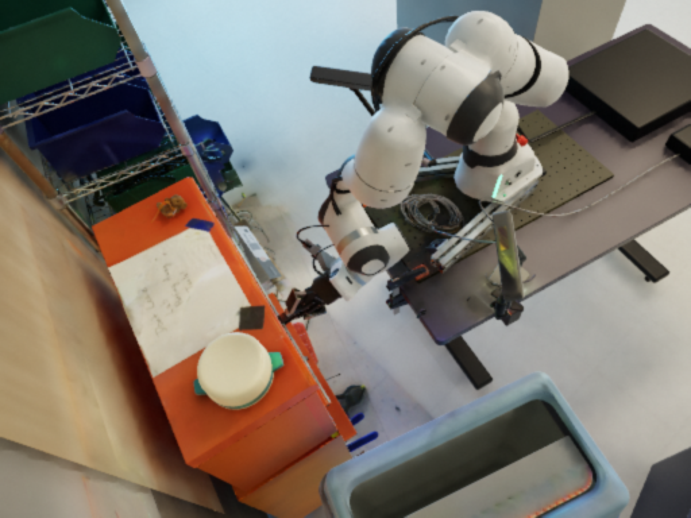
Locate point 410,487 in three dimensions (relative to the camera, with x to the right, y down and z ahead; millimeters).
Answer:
(163, 569, 1260)

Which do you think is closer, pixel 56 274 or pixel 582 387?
pixel 56 274

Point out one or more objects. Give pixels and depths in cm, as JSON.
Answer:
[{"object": "round tub", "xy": [226, 374], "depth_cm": 85.2}, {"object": "trash can lid", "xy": [547, 475], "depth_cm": 91.7}, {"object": "black bar clamp", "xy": [396, 281], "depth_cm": 120.2}, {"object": "white rectangular sheet", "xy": [169, 298], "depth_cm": 101.6}]

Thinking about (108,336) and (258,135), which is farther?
(258,135)

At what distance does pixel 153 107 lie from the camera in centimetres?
127.0

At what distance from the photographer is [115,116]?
1.12 meters

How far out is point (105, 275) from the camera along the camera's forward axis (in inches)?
52.56

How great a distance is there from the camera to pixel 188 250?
1072 millimetres

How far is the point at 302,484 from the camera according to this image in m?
1.33

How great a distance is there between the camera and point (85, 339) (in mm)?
939

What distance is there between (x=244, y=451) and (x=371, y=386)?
985 mm

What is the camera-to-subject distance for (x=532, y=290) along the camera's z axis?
1.20m

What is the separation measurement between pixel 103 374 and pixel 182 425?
18.5 cm

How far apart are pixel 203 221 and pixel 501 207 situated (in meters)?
0.72

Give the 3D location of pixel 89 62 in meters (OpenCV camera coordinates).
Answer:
(-0.518, -0.398, 1.026)

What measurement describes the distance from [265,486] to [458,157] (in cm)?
95.6

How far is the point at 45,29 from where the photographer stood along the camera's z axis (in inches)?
37.17

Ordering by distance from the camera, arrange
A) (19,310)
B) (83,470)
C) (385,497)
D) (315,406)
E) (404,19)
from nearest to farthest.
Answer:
1. (83,470)
2. (19,310)
3. (315,406)
4. (385,497)
5. (404,19)
